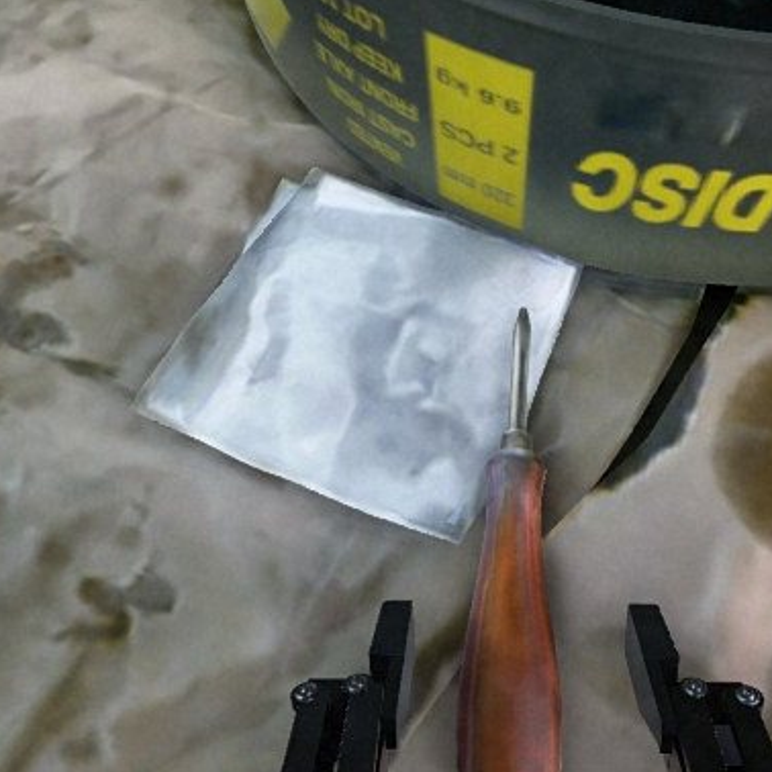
[request] What's the distance between the gripper's fingertips and the white square sheet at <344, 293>?
[reply] From the end effector fingertips to the white square sheet it is 116 mm.
[request] fingertip offset to point <546, 19> in gripper frame?
[reply] To bring the fingertips to point <546, 19>, the gripper must move 5 mm right, 136 mm up and 37 mm forward.
[request] lateral/vertical alignment correction for point <360, 450>
[reply] The gripper is lined up with point <360, 450> once it moves 44 mm left and 27 mm up.
[request] If the hand keeps moving straight where it points, how far until the fingertips are level with point <360, 450>?
[reply] Measured along the approach axis, the fingertips are short of point <360, 450> by 47 mm.
